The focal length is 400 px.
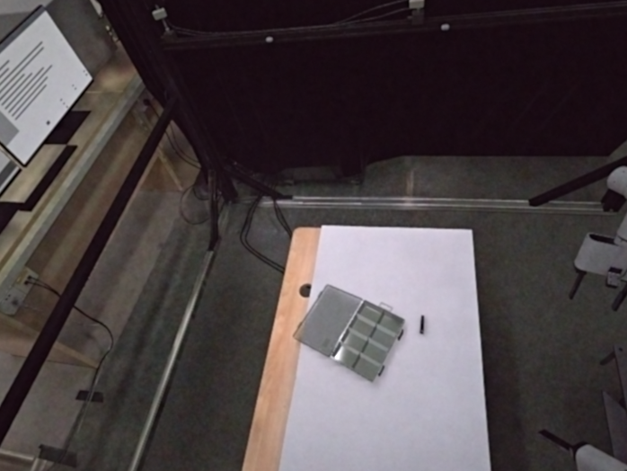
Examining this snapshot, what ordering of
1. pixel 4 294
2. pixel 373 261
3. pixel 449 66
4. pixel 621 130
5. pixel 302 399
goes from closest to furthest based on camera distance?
1. pixel 302 399
2. pixel 373 261
3. pixel 4 294
4. pixel 449 66
5. pixel 621 130

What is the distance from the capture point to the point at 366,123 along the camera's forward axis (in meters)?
2.06

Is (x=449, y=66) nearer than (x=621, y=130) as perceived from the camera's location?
Yes

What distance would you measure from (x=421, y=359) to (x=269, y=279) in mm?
1172

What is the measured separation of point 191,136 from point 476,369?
1648 mm

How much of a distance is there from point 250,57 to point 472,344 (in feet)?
4.91

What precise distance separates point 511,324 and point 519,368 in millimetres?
195

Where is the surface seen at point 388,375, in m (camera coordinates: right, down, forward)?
(0.204, 0.379, 1.088)

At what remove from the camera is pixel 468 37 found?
5.207 ft

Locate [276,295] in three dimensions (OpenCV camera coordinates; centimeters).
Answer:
(-19.2, 30.9, 207.1)

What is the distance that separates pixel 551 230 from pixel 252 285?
5.116 feet

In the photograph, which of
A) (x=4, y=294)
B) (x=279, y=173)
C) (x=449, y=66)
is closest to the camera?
(x=4, y=294)

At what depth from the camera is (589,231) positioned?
6.536 ft

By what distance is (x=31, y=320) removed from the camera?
64.42 inches

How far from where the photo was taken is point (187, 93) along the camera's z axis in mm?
1852

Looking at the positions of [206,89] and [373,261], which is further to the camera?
[206,89]

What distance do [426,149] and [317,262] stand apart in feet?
4.51

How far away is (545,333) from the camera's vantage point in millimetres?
1750

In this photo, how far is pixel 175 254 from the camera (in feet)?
7.65

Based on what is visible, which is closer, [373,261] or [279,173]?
[373,261]

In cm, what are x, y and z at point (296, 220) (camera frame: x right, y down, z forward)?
(-9.6, -8.6, 233.1)

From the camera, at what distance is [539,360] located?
1.69 metres

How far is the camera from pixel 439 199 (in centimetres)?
219.5
